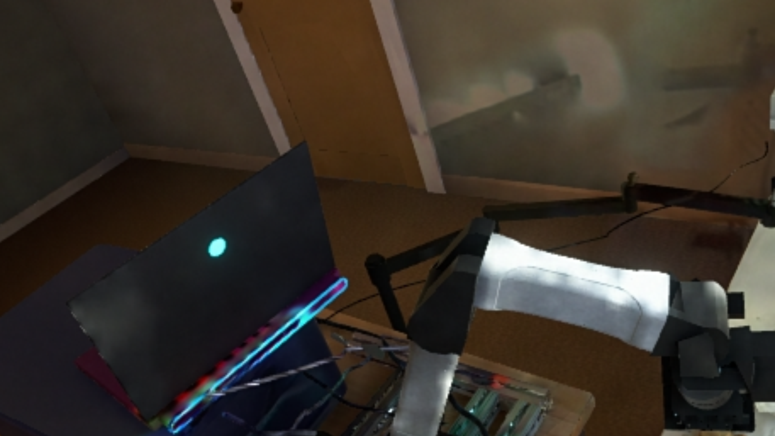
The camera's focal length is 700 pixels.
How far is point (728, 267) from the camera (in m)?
2.437
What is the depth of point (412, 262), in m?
1.303
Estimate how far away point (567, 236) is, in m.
2.813
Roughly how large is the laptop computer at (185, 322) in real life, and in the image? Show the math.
Physical size ≈ 42.6 cm
Endpoints: (96, 383), (327, 227)
Size in pixels = √((327 - 96)² + (383 - 227)²) = 279 px
